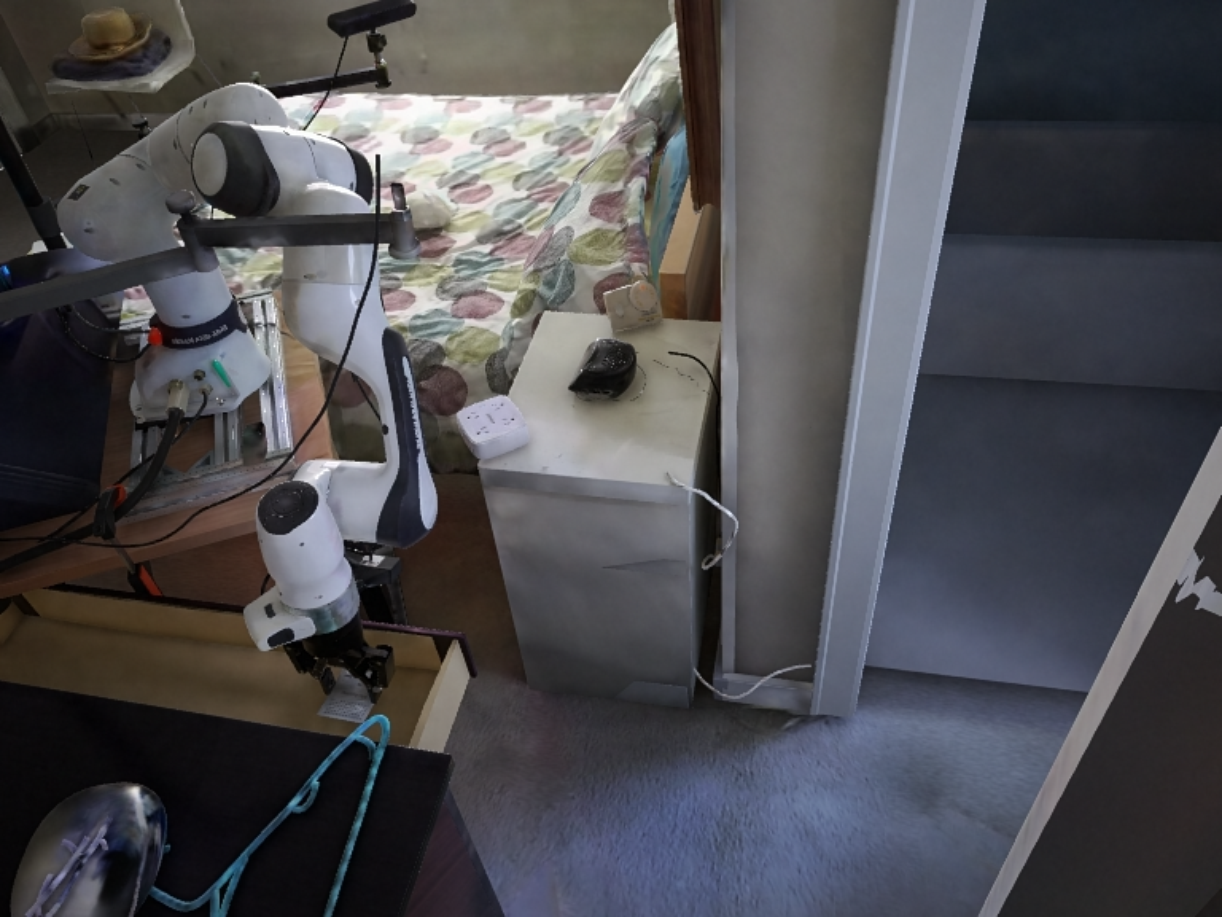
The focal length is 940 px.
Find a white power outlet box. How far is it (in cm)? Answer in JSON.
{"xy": [505, 422], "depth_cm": 157.5}
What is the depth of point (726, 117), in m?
1.116
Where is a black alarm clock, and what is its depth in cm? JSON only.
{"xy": [611, 379], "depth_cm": 163.9}
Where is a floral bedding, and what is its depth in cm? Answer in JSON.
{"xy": [584, 258], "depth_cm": 203.3}
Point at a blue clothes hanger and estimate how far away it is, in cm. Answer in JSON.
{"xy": [365, 798], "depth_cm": 103.4}
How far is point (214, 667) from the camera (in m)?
1.353
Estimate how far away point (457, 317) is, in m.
2.354
